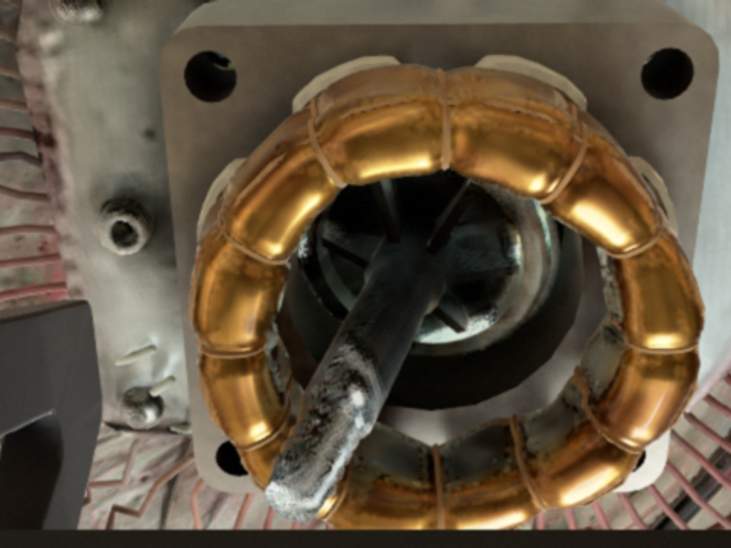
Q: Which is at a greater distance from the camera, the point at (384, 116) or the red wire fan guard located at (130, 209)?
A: The red wire fan guard located at (130, 209)
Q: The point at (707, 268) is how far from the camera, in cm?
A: About 14.4 cm
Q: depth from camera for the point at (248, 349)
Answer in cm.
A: About 10.8 cm
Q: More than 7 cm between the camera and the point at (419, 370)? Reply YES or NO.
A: YES
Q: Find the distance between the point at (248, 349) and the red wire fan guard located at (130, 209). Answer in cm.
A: About 3.8 cm
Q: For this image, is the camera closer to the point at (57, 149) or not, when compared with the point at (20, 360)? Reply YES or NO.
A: NO
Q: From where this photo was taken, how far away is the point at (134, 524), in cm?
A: About 23.2 cm
